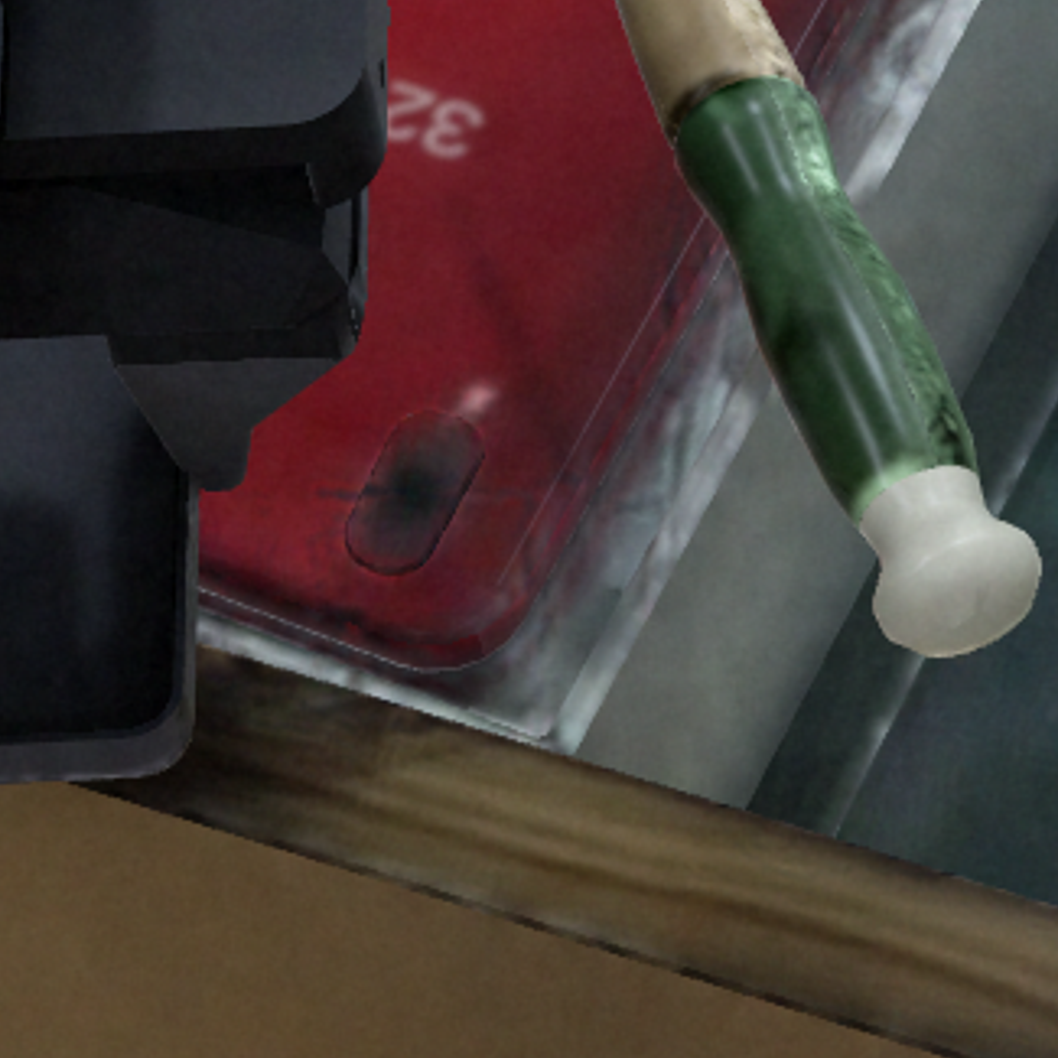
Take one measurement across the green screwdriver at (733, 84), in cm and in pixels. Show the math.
Real size ≈ 1.3 cm
Opposite edges: (658, 122), (790, 56)
Size in pixels = √((790 - 658)² + (122 - 56)²) = 148 px
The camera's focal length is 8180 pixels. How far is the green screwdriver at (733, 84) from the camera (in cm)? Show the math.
Distance = focal length · real size / size in pixels = 8180 · 1.3 / 148 = 71.9 cm
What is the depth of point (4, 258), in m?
0.641
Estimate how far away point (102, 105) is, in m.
0.624
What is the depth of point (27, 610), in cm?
71.3
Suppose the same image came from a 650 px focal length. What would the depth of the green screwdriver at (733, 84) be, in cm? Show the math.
Distance = focal length · real size / size in pixels = 650 · 1.3 / 148 = 5.7 cm
